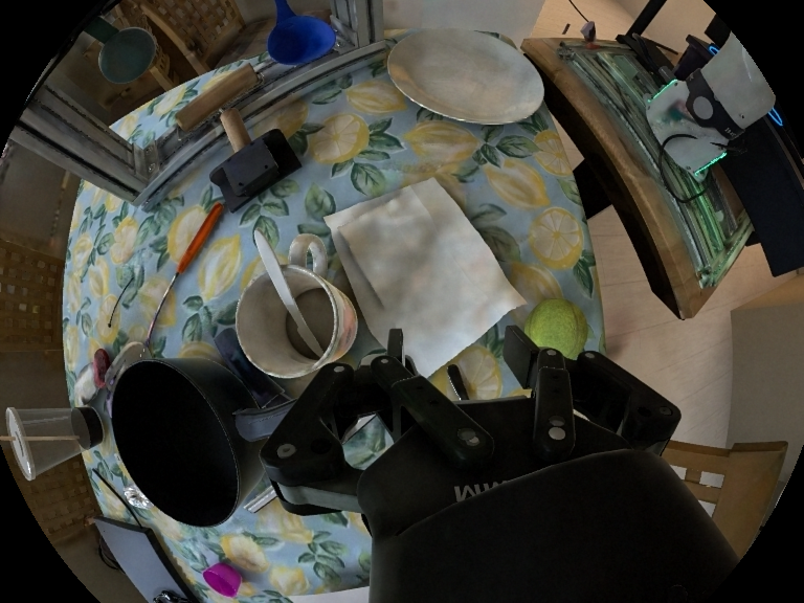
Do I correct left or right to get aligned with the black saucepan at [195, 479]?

left

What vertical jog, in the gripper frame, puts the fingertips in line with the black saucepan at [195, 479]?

down: 22.9 cm

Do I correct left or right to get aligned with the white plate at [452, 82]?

right

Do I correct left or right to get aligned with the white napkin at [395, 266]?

left

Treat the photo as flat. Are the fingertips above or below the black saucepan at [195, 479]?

above

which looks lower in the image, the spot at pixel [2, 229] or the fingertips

the fingertips

